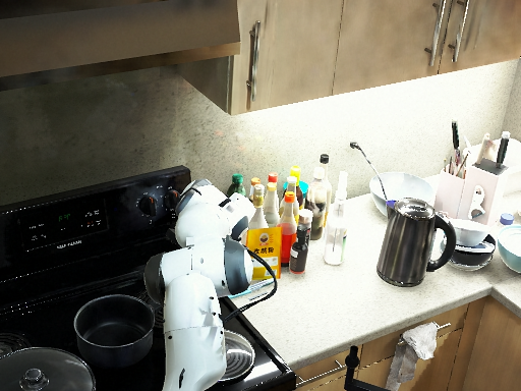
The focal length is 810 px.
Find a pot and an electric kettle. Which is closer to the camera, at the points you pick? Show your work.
Pot: pixel (118, 340), depth ≈ 203.7 cm
Electric kettle: pixel (407, 246), depth ≈ 236.0 cm
Depths: 203.7 < 236.0
Closer: pot
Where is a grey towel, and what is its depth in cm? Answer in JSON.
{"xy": [401, 366], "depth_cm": 239.4}
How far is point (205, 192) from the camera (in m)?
1.955
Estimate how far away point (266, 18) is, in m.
1.931
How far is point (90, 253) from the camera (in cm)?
222.2
